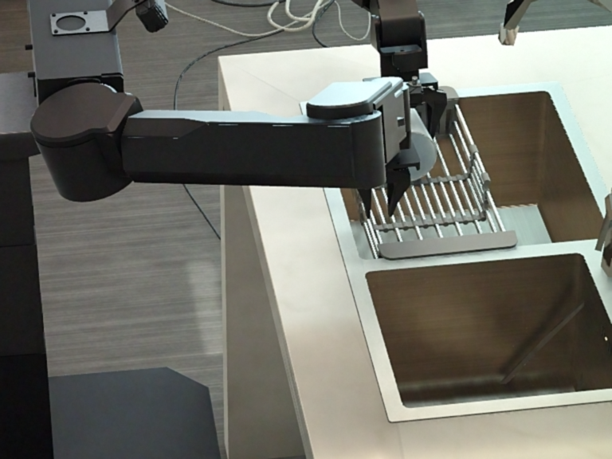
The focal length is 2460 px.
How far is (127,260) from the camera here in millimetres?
4702

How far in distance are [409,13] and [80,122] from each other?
25.91 inches

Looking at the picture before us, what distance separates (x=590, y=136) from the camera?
3640mm

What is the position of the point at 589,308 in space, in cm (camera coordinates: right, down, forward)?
(39.1, 10.9, 339.2)

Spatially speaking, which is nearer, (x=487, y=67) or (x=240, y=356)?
(x=487, y=67)

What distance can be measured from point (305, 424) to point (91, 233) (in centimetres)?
172.7

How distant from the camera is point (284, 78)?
3763mm

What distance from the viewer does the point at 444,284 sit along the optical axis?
340.0 centimetres

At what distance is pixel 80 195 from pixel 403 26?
648mm

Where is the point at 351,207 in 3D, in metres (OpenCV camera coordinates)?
(0.070, -0.034, 3.809)

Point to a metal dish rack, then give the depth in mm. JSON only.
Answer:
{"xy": [483, 193], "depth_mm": 3577}

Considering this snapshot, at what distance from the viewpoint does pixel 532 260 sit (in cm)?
340.0

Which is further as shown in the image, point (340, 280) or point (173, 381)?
point (173, 381)

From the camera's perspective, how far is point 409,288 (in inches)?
133.66

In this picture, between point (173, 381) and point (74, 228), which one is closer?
point (173, 381)

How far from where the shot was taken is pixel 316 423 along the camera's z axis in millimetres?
3113

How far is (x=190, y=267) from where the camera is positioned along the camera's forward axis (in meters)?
4.687

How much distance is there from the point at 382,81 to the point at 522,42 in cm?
79.4
